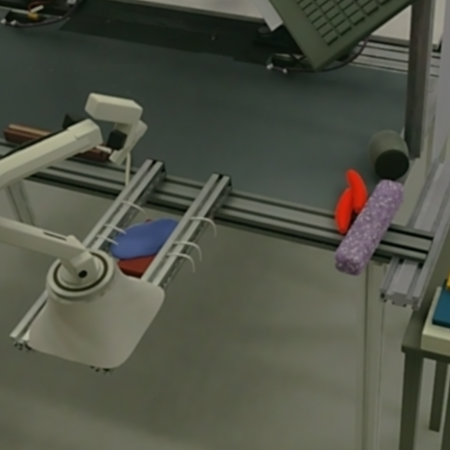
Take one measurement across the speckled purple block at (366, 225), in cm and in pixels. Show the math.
True size ≈ 4.8 cm
Opposite edges: (356, 219), (383, 235)
Size in pixels = √((383 - 356)² + (235 - 219)²) = 31 px
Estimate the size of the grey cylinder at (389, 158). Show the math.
True size ≈ 8.2 cm
Opposite edges: (380, 131), (396, 179)
Size in pixels = √((396 - 380)² + (179 - 131)²) = 51 px
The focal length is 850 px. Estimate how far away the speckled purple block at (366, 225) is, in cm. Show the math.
Depth = focal length × true size / size in pixels = 850 × 4.8 / 31 = 131.6 cm
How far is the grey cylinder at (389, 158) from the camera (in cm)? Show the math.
Depth = focal length × true size / size in pixels = 850 × 8.2 / 51 = 136.7 cm
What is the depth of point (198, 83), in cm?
159.2
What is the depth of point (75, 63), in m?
1.67
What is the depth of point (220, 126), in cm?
149.8
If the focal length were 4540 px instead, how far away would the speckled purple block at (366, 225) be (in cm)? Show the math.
Depth = focal length × true size / size in pixels = 4540 × 4.8 / 31 = 703.0 cm
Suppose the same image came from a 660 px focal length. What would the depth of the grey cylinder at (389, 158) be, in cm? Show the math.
Depth = focal length × true size / size in pixels = 660 × 8.2 / 51 = 106.1 cm
